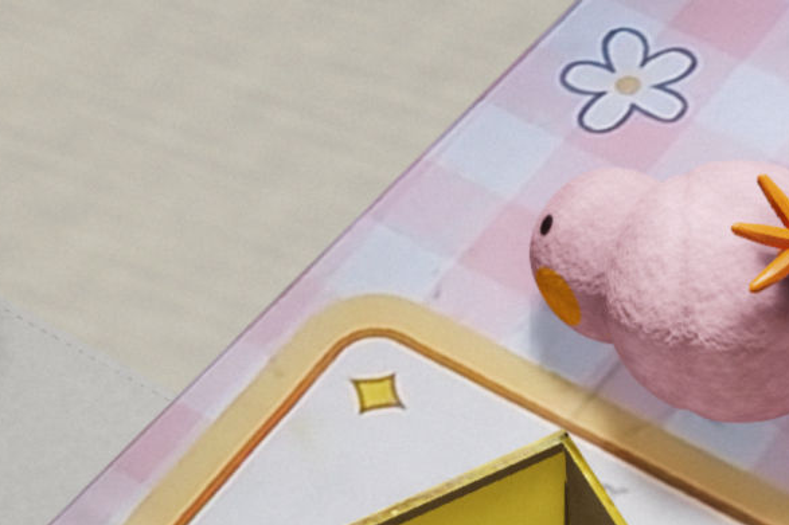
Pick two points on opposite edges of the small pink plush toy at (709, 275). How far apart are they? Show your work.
True size ≈ 6.5 cm
Edges: (709, 162), (709, 420)
Apparent size = 420 - 162 = 258 px
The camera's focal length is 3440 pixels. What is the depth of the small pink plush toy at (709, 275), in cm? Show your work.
Distance from the camera = focal length × true size / apparent size = 3440 × 6.5 / 258 = 86.7 cm
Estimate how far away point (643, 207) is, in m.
0.87
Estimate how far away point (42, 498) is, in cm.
146.3
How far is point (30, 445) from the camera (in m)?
1.48
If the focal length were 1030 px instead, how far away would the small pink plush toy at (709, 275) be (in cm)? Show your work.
Distance from the camera = focal length × true size / apparent size = 1030 × 6.5 / 258 = 25.9 cm
